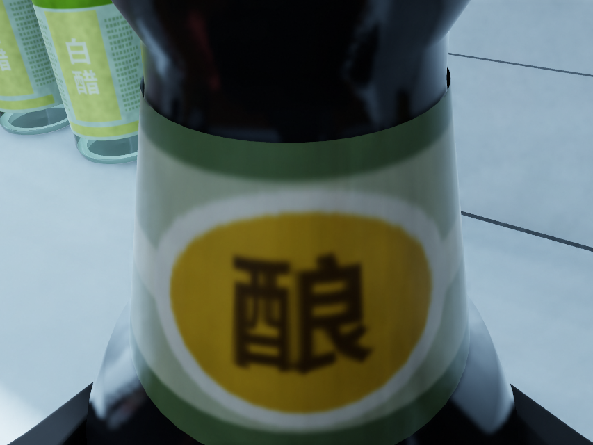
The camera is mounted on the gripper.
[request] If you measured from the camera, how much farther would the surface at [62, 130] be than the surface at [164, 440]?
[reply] 35 cm
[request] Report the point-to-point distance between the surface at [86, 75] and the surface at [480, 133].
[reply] 24 cm
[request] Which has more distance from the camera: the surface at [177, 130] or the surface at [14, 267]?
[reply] the surface at [14, 267]
